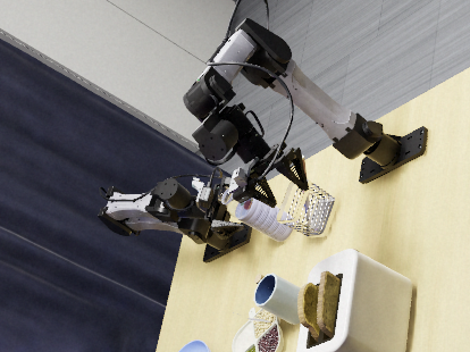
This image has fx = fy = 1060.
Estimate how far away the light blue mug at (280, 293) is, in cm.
234.9
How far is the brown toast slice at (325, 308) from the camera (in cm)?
213.8
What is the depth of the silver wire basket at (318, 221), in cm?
246.6
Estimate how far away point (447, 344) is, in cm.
198.4
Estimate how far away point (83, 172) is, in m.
3.667
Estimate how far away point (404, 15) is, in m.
4.081
